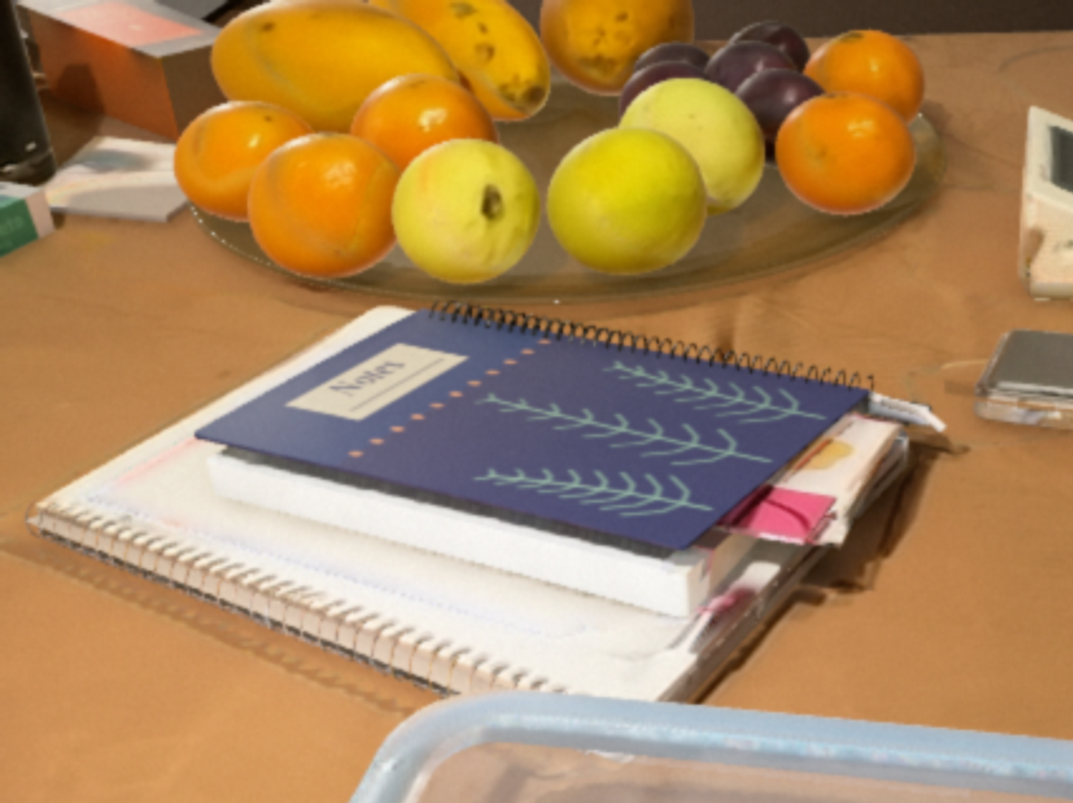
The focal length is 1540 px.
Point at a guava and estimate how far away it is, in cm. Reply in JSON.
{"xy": [483, 193], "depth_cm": 72.1}
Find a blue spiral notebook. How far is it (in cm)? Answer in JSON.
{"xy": [415, 440], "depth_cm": 55.7}
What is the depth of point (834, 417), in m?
0.564
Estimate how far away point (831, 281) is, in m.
0.749
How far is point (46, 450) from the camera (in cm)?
65.5
